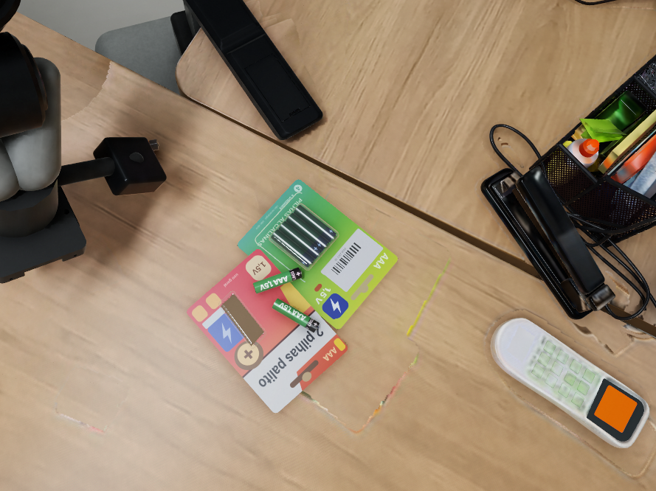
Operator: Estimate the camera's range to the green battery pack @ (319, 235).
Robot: Its depth is about 56.6 centimeters.
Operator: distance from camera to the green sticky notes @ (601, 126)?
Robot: Depth: 59.2 centimeters.
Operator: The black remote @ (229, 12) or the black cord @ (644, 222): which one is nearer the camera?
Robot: the black cord
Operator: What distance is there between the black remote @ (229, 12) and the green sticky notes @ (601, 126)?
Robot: It's about 37.4 centimeters.
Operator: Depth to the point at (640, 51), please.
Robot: Roughly 66.3 centimeters.
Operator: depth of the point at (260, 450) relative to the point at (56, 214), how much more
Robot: About 7.8 centimeters further away.
